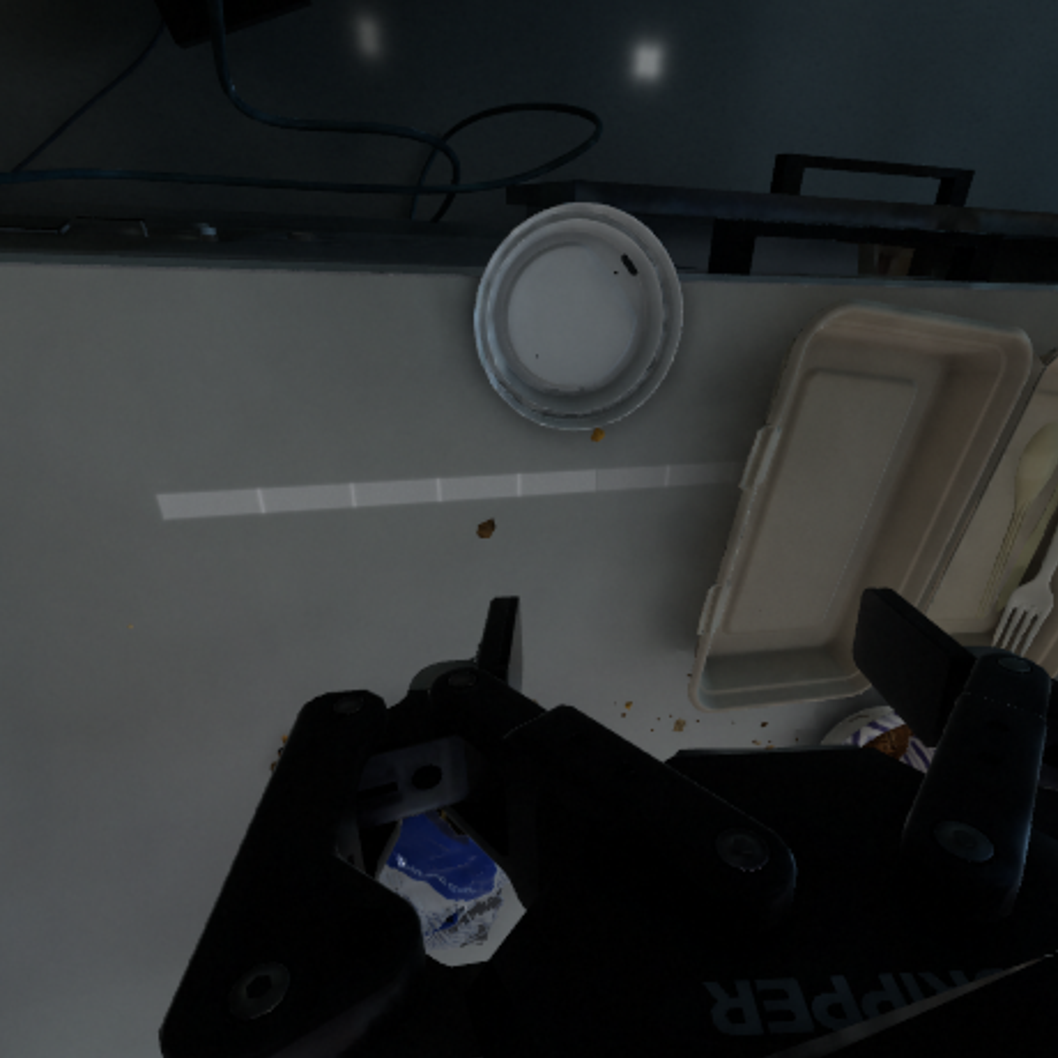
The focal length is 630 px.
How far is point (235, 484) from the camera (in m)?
0.28
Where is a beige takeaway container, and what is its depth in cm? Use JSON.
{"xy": [905, 401], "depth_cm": 33.6}
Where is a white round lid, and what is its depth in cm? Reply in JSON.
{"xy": [580, 339], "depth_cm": 28.7}
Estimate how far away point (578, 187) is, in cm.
45.9
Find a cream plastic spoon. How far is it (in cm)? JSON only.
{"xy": [1038, 474], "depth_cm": 40.0}
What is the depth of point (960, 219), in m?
0.55
